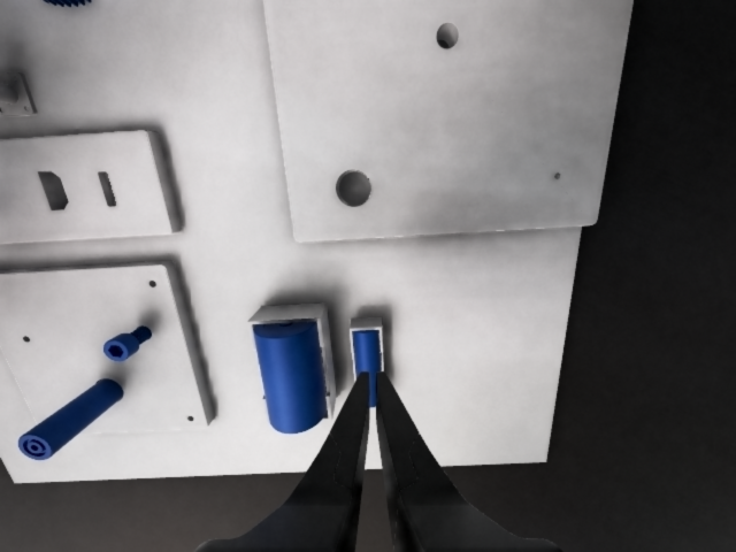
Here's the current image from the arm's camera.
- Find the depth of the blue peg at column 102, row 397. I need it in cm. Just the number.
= 16.5
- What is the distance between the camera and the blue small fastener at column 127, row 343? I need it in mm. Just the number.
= 148
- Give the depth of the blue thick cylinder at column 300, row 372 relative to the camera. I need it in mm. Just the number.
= 145
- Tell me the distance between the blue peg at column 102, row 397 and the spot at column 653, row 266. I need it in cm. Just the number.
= 32.9
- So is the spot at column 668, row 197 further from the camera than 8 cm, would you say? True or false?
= true
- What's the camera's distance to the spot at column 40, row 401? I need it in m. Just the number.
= 0.179
